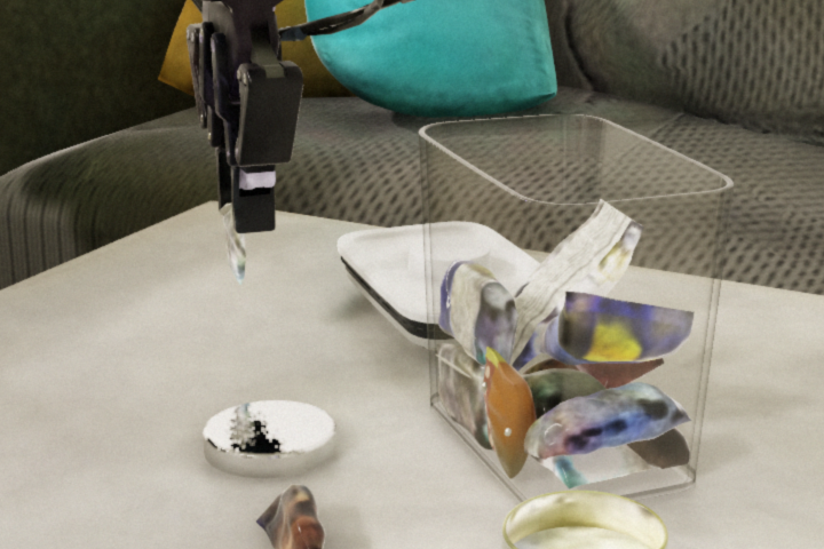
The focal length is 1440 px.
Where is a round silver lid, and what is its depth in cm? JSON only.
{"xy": [234, 436], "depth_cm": 68.9}
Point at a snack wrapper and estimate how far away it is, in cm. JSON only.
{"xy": [622, 427], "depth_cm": 63.9}
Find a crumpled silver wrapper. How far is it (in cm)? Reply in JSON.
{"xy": [238, 263], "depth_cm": 79.1}
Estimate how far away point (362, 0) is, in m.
1.35
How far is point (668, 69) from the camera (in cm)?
155.8
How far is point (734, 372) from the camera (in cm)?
81.5
